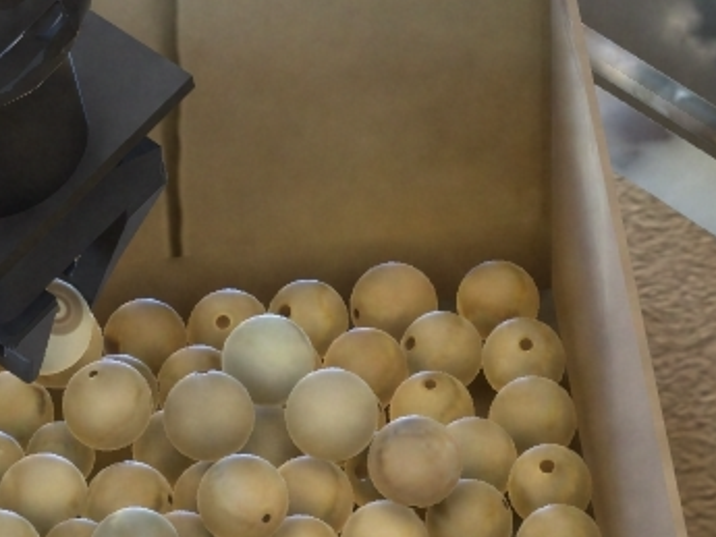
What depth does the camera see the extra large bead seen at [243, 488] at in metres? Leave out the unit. 1.54
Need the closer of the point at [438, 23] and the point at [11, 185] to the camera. point at [11, 185]
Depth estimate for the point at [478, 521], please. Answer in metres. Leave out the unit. 1.56
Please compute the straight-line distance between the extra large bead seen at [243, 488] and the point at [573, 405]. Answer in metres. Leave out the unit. 0.13
